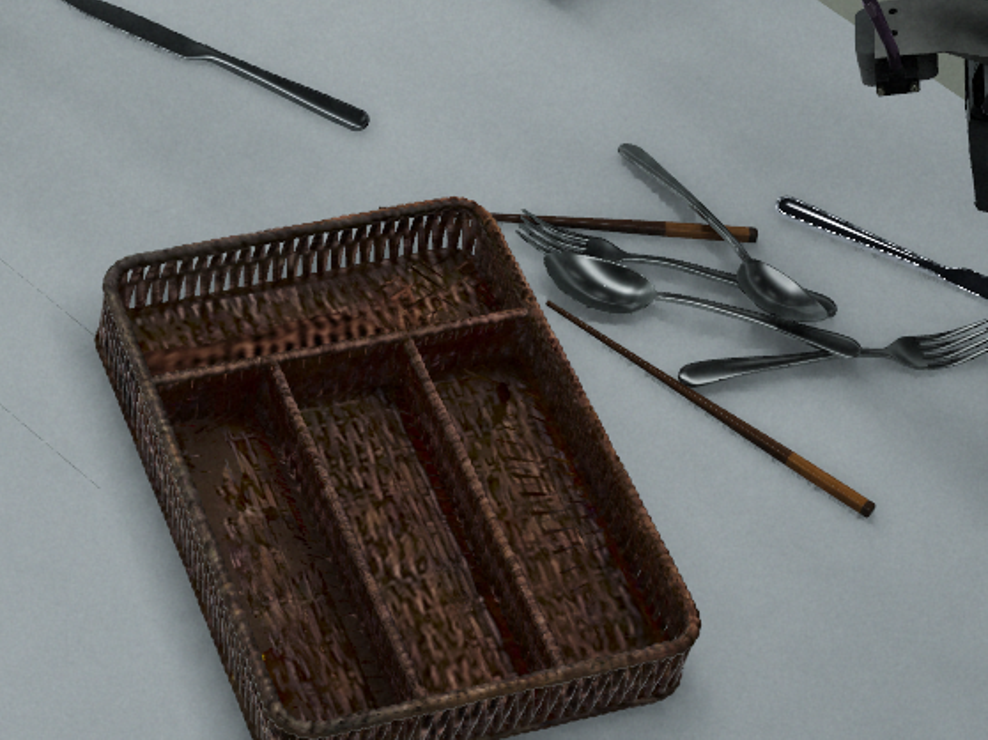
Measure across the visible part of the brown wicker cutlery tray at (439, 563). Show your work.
Real span ≈ 24.8 cm
Edges: (182, 563), (589, 400)
Apparent span = √((589 − 182)² + (563 − 400)²) = 438 px
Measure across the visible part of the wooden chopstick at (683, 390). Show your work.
Real span ≈ 22.7 cm
Edges: (547, 302), (872, 512)
Apparent span = √((872 − 547)² + (512 − 302)²) = 387 px
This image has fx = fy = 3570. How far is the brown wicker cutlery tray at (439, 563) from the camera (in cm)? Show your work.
Distance = focal length × real span ÷ apparent span = 3570 × 24.8 ÷ 438 = 202.1 cm
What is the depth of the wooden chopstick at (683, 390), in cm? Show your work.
Distance = focal length × real span ÷ apparent span = 3570 × 22.7 ÷ 387 = 209.4 cm
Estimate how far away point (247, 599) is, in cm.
191.8
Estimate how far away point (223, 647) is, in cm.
188.6
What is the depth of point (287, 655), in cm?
189.6
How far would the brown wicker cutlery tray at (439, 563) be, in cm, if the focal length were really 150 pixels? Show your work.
Distance = focal length × real span ÷ apparent span = 150 × 24.8 ÷ 438 = 8.5 cm
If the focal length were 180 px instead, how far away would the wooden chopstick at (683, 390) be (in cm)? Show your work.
Distance = focal length × real span ÷ apparent span = 180 × 22.7 ÷ 387 = 10.6 cm
